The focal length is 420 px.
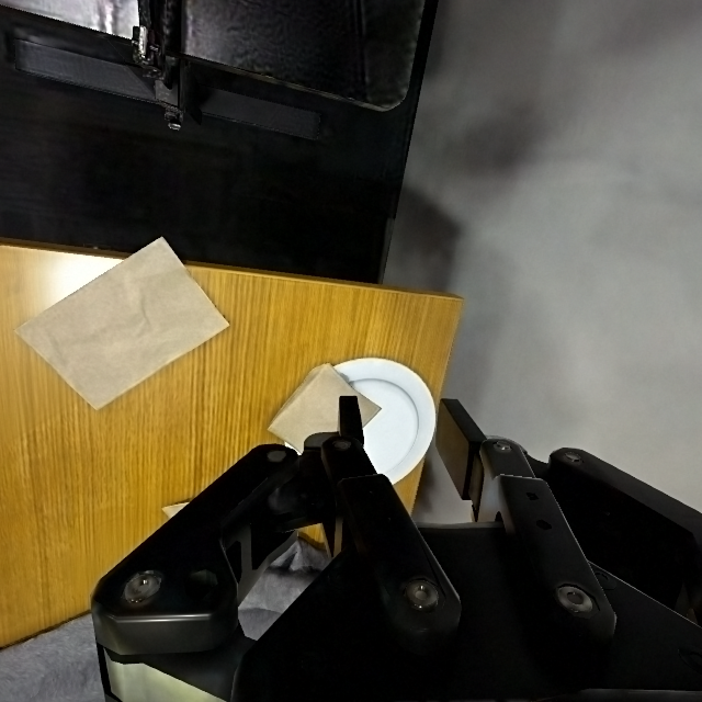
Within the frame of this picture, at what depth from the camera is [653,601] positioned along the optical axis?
3.04 inches

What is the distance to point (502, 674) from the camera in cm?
6.3

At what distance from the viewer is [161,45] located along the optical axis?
0.29 m

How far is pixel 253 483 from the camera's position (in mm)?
102

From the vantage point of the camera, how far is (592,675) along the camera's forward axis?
2.49 inches

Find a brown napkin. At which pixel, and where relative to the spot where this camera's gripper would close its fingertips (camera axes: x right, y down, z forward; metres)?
[129, 318], offset (-0.233, -0.058, 0.238)

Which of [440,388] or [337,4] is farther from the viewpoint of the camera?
[440,388]

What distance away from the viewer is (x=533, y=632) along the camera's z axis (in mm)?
70

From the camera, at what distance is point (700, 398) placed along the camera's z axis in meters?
0.39

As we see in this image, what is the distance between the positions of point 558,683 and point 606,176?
589mm

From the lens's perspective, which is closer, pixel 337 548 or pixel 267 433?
pixel 337 548

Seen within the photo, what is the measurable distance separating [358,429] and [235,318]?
326mm

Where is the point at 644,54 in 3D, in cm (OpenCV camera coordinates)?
(33.1, -33.4, 47.5)

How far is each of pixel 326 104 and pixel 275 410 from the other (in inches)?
36.19

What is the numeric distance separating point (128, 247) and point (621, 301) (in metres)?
1.09

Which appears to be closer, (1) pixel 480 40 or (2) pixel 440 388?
(2) pixel 440 388

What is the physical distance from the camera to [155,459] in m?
0.47

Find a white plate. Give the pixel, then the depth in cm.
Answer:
(415, 412), 51.1 cm

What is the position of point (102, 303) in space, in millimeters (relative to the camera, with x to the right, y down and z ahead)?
(-235, -45, 398)
